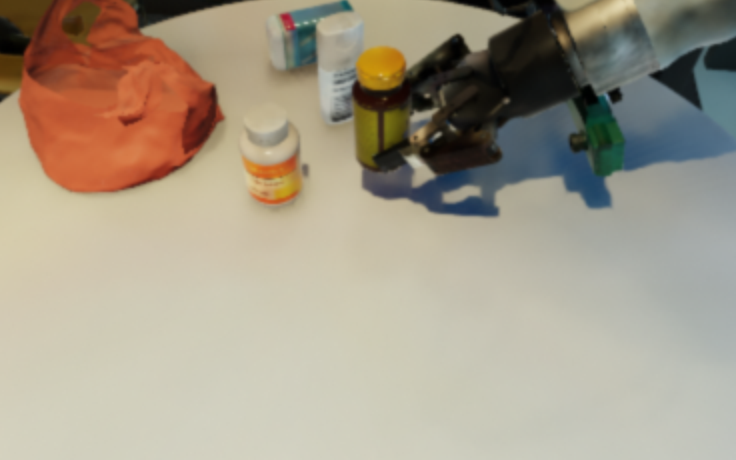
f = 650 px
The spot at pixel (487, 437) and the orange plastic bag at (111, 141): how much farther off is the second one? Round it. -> 4 inches more distance.
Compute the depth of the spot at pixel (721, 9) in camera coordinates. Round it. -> Looks like 18 inches.
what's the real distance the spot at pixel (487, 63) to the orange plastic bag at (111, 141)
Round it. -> approx 14 inches
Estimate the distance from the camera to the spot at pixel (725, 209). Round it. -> Roughly 25 inches from the viewpoint.
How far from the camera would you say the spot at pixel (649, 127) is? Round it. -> 28 inches.
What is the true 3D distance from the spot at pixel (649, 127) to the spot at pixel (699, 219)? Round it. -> It comes to 5 inches.
